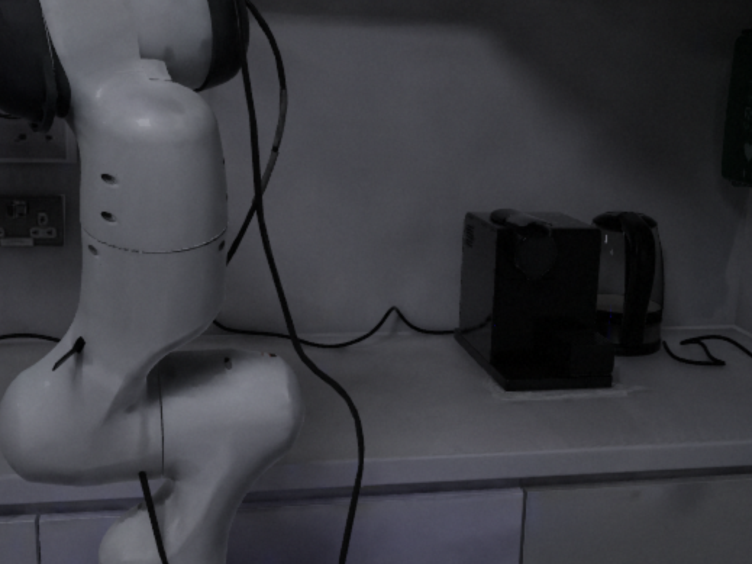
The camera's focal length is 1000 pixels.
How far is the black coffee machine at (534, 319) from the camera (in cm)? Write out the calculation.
Actual size ≈ 27.3 cm
Endpoints: (534, 212), (534, 389)
Apparent size = 389 - 212 = 177 px
Distance = focal length × actual size / apparent size = 1000 × 27.3 / 177 = 154.2 cm
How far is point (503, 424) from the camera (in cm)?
139.4
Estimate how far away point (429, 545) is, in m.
1.300
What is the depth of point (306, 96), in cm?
170.4
